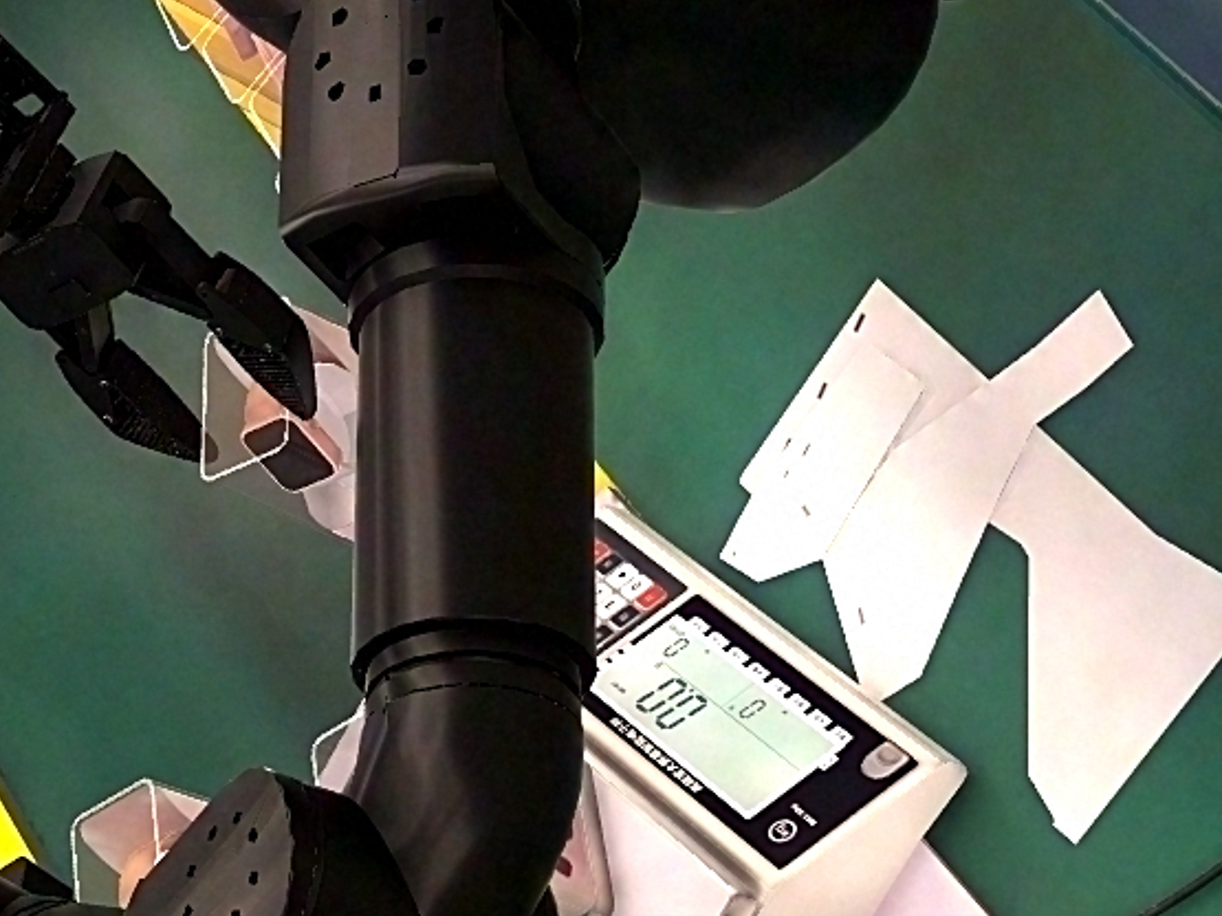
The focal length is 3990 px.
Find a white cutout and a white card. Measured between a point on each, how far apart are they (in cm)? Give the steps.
White cutout: pixel (963, 459), depth ~ 198.7 cm
White card: pixel (817, 507), depth ~ 204.7 cm
Difference in the image plane ~ 6.8 cm
Depth difference = 204.7 - 198.7 = 6.0 cm
Straight-line distance = sqrt(difference in the image plane**2 + depth difference**2) = sqrt(6.8**2 + 6.0**2) = 9.1 cm
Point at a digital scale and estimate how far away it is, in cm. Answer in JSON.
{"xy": [767, 793], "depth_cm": 192.9}
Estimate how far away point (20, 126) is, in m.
1.94
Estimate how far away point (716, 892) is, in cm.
188.1
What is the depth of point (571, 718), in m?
1.35
